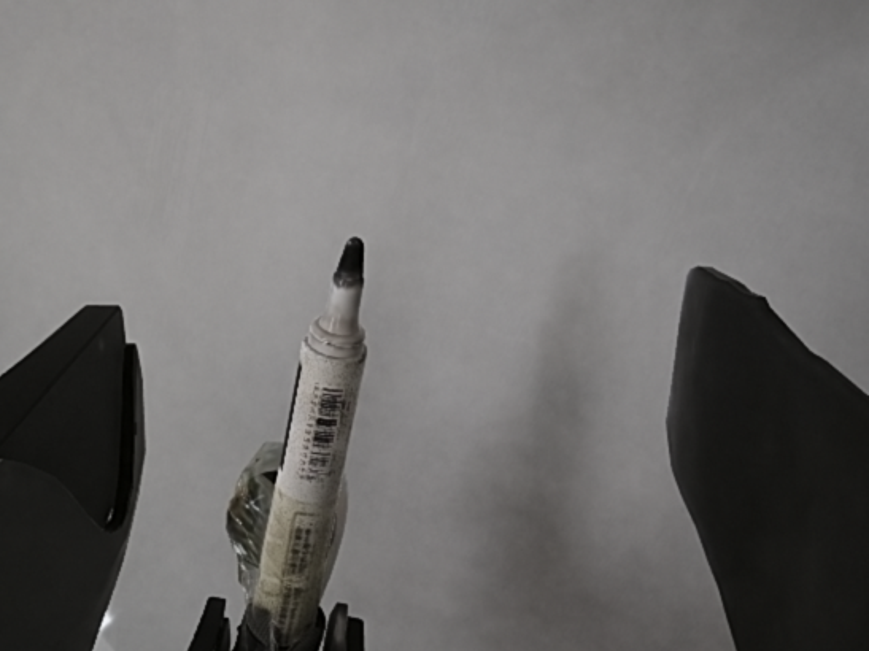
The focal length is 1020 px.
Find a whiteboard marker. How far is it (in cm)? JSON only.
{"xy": [280, 546], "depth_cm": 23.6}
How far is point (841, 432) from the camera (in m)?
0.086
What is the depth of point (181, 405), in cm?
34.1
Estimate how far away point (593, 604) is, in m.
0.342
